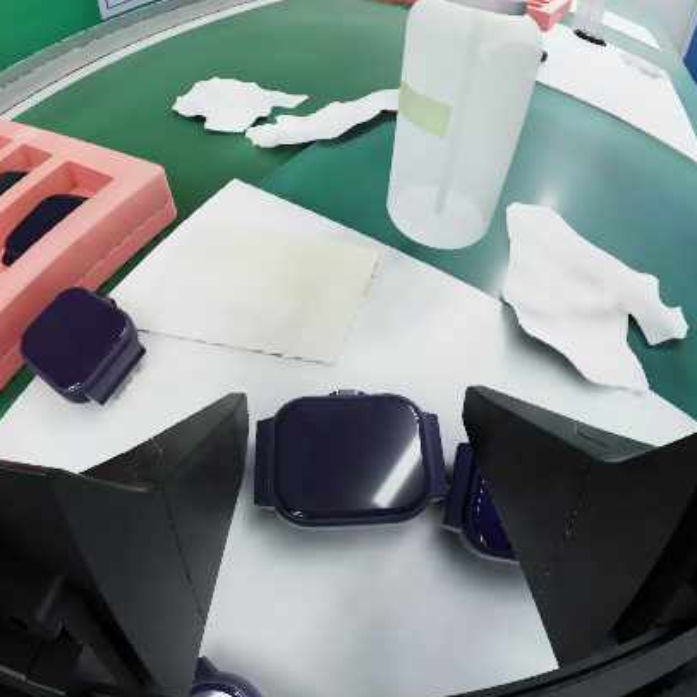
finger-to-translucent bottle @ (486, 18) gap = 5.3 inches
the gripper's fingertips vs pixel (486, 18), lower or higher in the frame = lower
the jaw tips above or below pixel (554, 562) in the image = above
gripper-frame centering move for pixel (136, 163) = 4.4 inches left, then 3.1 inches up
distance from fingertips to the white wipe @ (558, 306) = 4.9 inches
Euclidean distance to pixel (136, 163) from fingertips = 7.6 inches
